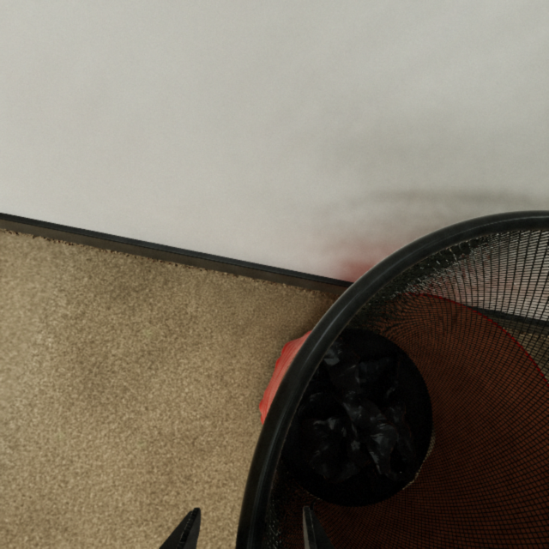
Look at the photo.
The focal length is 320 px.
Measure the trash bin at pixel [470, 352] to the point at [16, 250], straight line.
479 millimetres.
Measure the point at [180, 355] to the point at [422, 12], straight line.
346 millimetres.
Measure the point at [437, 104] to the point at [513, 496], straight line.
290 millimetres.
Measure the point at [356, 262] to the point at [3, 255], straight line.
388 millimetres.
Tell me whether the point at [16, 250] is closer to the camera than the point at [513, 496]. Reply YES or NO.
NO.
